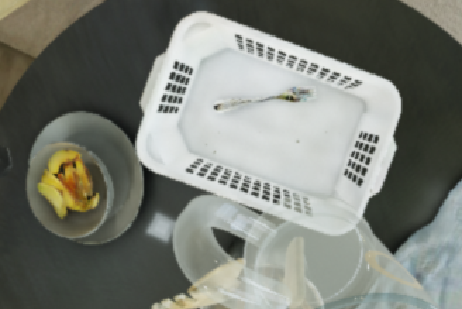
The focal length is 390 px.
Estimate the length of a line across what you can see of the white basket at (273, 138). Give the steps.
Actual span: about 29.9 cm
Opposite edges: (147, 79), (388, 167)
Apparent span = sqrt((388 - 147)^2 + (167 - 79)^2) = 257 px
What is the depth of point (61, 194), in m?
0.53
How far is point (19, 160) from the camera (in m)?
0.56
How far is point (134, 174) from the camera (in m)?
0.55
